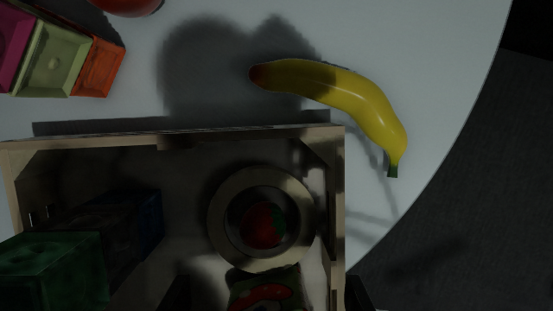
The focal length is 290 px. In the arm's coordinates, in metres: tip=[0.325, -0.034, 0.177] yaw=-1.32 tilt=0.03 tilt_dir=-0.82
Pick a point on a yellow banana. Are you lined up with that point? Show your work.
Yellow banana: at (345, 98)
Spot straight below the gripper: (267, 212)
Error right in the picture ≈ 0.071 m
Error up in the picture ≈ 0.107 m
Picture right, in the arm's axes = (cos(yaw), sin(yaw)) = (cos(-1.32), sin(-1.32)) = (0.248, -0.969)
Picture up, in the arm's axes = (-sin(yaw), cos(yaw)) = (0.969, 0.248)
Move = error right × picture right + error up × picture up = 0.071 × (0.248, -0.969) + 0.107 × (0.969, 0.248) = (0.121, -0.042) m
Target = tip + move = (0.325, -0.034) + (0.121, -0.042) = (0.446, -0.076) m
Distance to move = √(0.121² + (-0.042)²) = 0.128 m
Lined up (within 0.02 m)? 0.128 ≥ 0.02, so no
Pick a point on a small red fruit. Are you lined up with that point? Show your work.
Small red fruit: at (257, 223)
Spot straight below the gripper: (267, 212)
Error right in the picture ≈ -0.009 m
Error up in the picture ≈ -0.008 m
Picture right, in the arm's axes = (cos(yaw), sin(yaw)) = (cos(-1.32), sin(-1.32)) = (0.248, -0.969)
Picture up, in the arm's axes = (-sin(yaw), cos(yaw)) = (0.969, 0.248)
Move = error right × picture right + error up × picture up = -0.009 × (0.248, -0.969) + (-0.008) × (0.969, 0.248) = (-0.010, 0.007) m
Target = tip + move = (0.325, -0.034) + (-0.010, 0.007) = (0.315, -0.027) m
Distance to move = √((-0.010)² + 0.007²) = 0.012 m
Lined up (within 0.02 m)? 0.012 < 0.02, so yes
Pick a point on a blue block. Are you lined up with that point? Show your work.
Blue block: at (149, 212)
Spot straight below the gripper: (267, 212)
Error right in the picture ≈ -0.115 m
Error up in the picture ≈ -0.002 m
Picture right, in the arm's axes = (cos(yaw), sin(yaw)) = (cos(-1.32), sin(-1.32)) = (0.248, -0.969)
Picture up, in the arm's axes = (-sin(yaw), cos(yaw)) = (0.969, 0.248)
Move = error right × picture right + error up × picture up = -0.115 × (0.248, -0.969) + (-0.002) × (0.969, 0.248) = (-0.030, 0.111) m
Target = tip + move = (0.325, -0.034) + (-0.030, 0.111) = (0.295, 0.077) m
Distance to move = √((-0.030)² + 0.111²) = 0.115 m
Lined up (within 0.02 m)? 0.115 ≥ 0.02, so no
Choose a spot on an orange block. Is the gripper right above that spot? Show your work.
Orange block: at (97, 74)
Spot straight below the gripper: (267, 212)
Error right in the picture ≈ -0.152 m
Error up in the picture ≈ 0.129 m
Picture right, in the arm's axes = (cos(yaw), sin(yaw)) = (cos(-1.32), sin(-1.32)) = (0.248, -0.969)
Picture up, in the arm's axes = (-sin(yaw), cos(yaw)) = (0.969, 0.248)
Move = error right × picture right + error up × picture up = -0.152 × (0.248, -0.969) + 0.129 × (0.969, 0.248) = (0.087, 0.179) m
Target = tip + move = (0.325, -0.034) + (0.087, 0.179) = (0.412, 0.145) m
Distance to move = √(0.087² + 0.179²) = 0.199 m
Lined up (within 0.02 m)? 0.199 ≥ 0.02, so no
